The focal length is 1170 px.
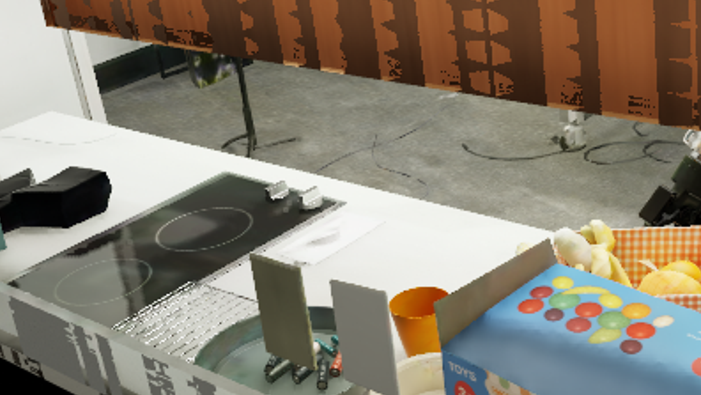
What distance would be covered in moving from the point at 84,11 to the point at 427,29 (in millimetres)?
475

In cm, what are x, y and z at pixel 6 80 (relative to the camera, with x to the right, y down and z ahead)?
(-76.0, -25.9, 264.3)

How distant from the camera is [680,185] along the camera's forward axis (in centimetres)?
169.4

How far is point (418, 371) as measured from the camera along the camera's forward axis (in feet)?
4.62

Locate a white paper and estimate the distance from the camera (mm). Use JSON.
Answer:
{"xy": [319, 238], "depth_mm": 1837}

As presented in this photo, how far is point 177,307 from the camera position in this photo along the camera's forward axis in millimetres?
1722

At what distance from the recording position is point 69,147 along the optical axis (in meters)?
2.44

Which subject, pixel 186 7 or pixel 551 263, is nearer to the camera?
pixel 186 7

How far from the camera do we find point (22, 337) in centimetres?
164.3

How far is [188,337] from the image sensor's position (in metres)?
1.64

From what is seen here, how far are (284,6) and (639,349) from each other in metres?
0.47

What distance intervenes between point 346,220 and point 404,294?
0.42 meters

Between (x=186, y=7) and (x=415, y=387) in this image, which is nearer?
(x=186, y=7)

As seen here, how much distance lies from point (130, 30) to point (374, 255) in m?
0.71

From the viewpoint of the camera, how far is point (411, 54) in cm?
91.1

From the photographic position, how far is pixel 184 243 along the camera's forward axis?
75.30 inches

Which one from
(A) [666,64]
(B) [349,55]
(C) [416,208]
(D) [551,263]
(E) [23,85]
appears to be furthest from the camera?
(E) [23,85]

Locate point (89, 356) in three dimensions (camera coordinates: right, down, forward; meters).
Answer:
(-0.332, 0.203, 1.520)
